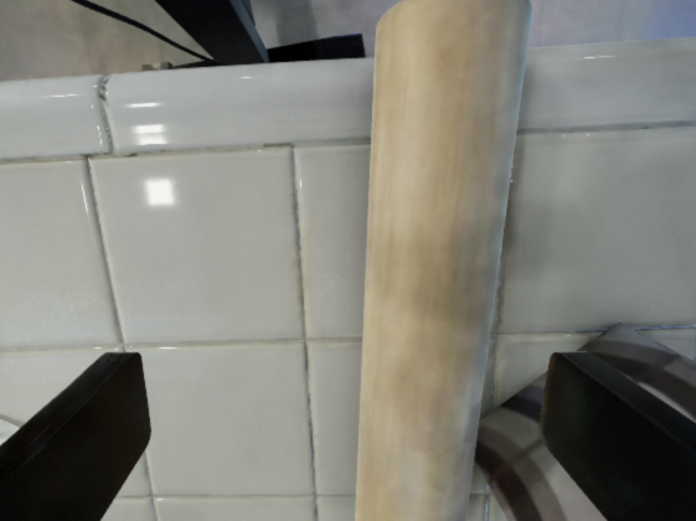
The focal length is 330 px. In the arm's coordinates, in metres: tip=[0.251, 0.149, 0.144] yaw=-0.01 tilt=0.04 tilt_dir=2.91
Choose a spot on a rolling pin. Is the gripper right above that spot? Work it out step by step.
Rolling pin: pixel (405, 484)
Where the gripper would land: (334, 254)
Gap right in the picture ≈ 0.031 m
Gap up in the picture ≈ -0.091 m
Picture right, in the arm's axes = (cos(yaw), sin(yaw)) = (cos(-0.01), sin(-0.01)) = (1.000, -0.010)
Picture up, in the arm's axes = (-sin(yaw), cos(yaw)) = (0.010, 1.000)
Move = gap right × picture right + gap up × picture up = 0.031 × (1.000, -0.010) + (-0.091) × (0.010, 1.000) = (0.030, -0.091) m
Target = tip + move = (0.251, 0.149) + (0.030, -0.091) = (0.281, 0.058) m
Length of the move = √(0.030² + (-0.091)²) = 0.096 m
Lined up (within 0.02 m)? 0.096 ≥ 0.02, so no
